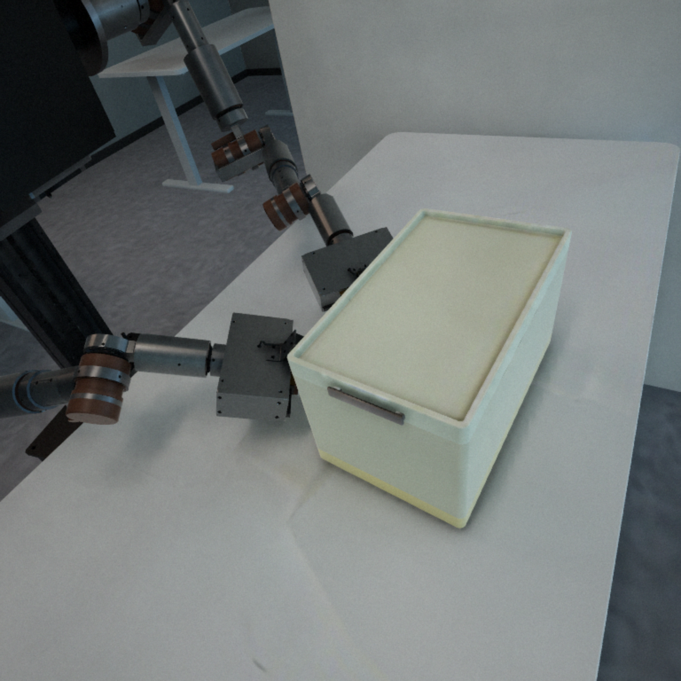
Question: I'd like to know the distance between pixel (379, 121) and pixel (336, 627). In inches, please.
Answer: Pixel (379, 121) and pixel (336, 627) sit about 50.9 inches from each other.

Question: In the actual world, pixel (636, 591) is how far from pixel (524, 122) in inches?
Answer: Taking depth into account, pixel (636, 591) and pixel (524, 122) are 46.4 inches apart.

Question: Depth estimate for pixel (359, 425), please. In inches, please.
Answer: Seen from the camera, pixel (359, 425) lies at a depth of 18.7 inches.

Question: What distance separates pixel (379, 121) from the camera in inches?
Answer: Pixel (379, 121) sits 53.9 inches from the camera.

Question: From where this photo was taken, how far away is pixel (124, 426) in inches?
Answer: The picture puts pixel (124, 426) at a depth of 27.3 inches.

